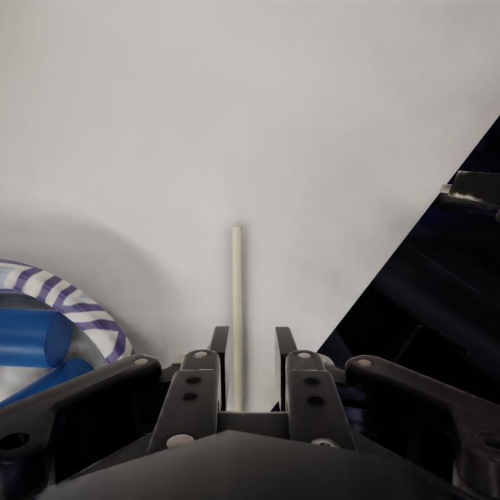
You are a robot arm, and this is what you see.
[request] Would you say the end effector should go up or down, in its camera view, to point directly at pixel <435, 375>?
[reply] down
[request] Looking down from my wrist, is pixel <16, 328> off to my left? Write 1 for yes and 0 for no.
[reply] 1
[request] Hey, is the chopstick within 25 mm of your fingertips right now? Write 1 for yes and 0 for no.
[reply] 0
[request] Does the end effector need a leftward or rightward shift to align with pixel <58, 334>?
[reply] left
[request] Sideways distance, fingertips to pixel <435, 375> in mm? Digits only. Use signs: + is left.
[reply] -142
